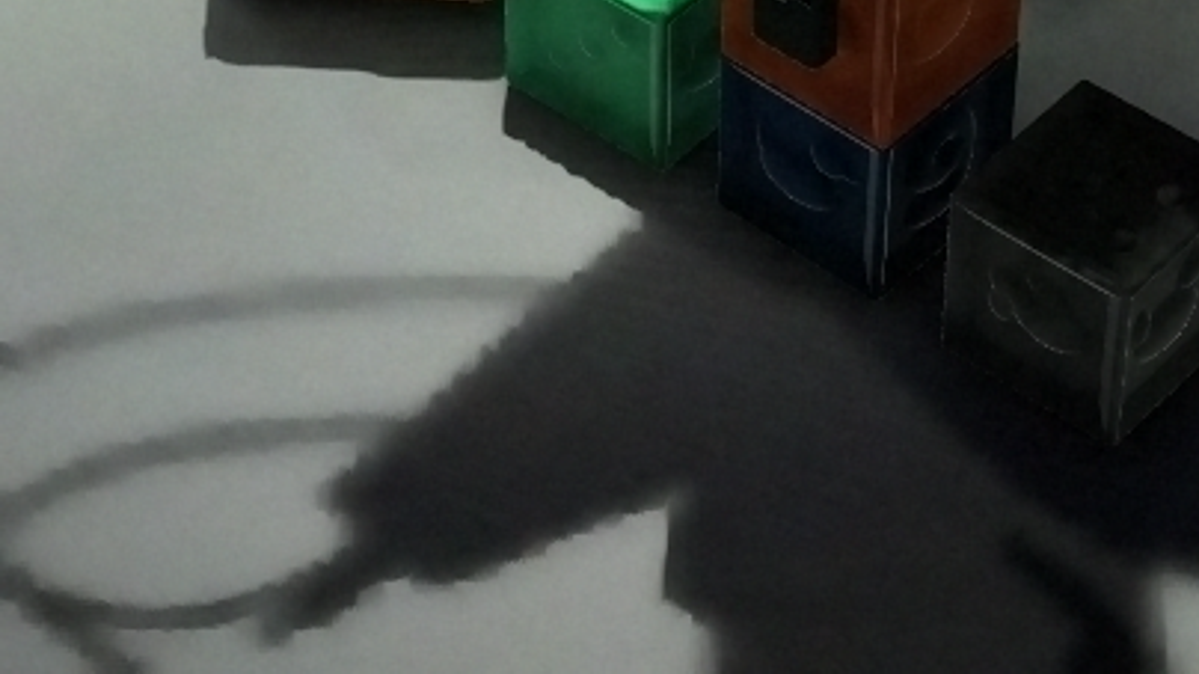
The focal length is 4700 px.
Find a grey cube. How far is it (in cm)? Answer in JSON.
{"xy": [1132, 221], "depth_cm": 113.7}
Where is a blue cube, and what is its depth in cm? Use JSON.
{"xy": [897, 209], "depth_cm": 117.4}
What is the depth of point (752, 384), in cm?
115.9
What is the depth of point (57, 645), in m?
1.086
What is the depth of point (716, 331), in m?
1.172
